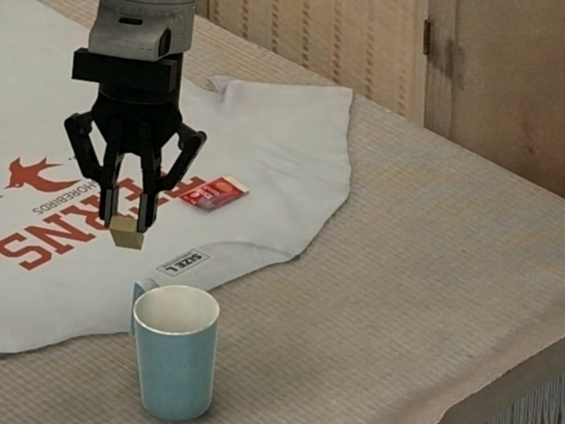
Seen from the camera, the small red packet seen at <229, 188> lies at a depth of 3.28 metres.
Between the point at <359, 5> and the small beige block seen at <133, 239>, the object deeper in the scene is the point at <359, 5>.
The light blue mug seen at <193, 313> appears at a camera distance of 2.97 metres.
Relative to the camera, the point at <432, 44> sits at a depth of 3.40 metres.
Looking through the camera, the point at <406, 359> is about 3.04 metres away.
